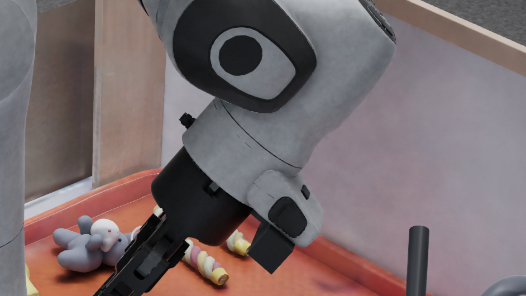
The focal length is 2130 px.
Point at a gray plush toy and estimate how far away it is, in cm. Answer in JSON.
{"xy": [85, 247], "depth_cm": 182.3}
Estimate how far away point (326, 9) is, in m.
1.578
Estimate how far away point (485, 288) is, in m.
1.753
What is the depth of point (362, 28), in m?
1.583
